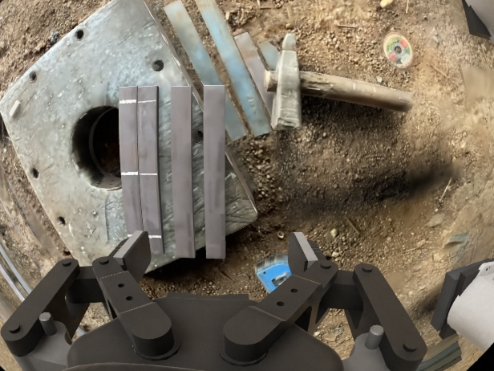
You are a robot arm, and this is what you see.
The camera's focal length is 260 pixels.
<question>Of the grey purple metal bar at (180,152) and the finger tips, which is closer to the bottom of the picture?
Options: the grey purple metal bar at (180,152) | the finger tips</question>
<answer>the finger tips</answer>
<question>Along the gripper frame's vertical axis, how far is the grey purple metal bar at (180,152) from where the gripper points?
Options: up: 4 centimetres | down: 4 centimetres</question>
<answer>up: 4 centimetres</answer>
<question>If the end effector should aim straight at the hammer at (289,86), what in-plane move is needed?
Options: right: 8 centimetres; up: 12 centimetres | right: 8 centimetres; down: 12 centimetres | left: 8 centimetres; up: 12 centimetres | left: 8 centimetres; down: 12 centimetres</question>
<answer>right: 8 centimetres; up: 12 centimetres</answer>
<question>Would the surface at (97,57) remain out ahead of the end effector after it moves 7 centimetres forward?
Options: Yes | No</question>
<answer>Yes</answer>
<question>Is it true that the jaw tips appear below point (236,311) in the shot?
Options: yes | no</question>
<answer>no</answer>
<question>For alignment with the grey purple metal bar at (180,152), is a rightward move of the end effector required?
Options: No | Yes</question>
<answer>No</answer>
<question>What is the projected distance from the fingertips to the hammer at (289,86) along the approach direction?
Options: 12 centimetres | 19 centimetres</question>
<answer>19 centimetres</answer>
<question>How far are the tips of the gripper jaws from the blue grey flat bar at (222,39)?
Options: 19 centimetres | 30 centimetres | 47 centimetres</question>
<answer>30 centimetres</answer>
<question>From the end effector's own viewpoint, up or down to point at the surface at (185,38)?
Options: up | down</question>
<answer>up</answer>
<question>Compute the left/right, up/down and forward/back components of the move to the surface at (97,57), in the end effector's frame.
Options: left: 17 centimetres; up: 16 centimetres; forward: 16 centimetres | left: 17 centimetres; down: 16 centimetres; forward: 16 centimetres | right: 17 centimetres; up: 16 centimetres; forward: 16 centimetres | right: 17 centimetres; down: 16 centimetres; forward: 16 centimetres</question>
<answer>left: 17 centimetres; up: 16 centimetres; forward: 16 centimetres</answer>
